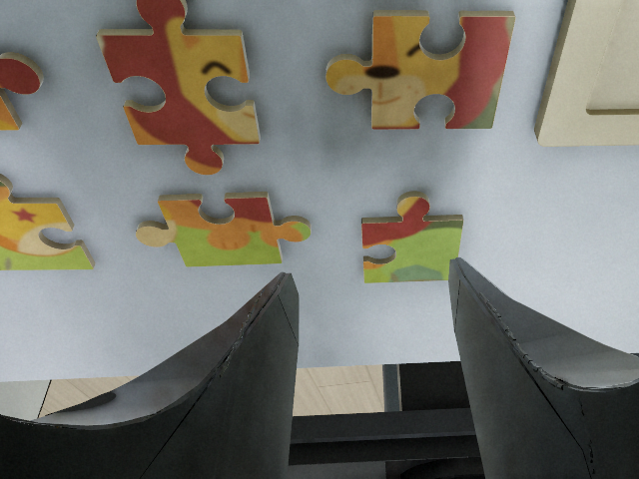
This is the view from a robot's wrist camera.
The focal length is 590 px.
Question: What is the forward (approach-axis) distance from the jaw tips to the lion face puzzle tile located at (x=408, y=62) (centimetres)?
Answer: 2.5

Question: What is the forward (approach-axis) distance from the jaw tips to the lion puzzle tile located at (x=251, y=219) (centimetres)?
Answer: 2.4

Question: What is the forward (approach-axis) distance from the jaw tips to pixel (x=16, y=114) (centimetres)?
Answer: 2.8

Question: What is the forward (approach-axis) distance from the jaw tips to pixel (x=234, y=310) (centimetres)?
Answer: 2.4

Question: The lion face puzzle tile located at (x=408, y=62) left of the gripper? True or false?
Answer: false

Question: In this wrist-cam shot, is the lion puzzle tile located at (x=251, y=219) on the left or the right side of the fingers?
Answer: left

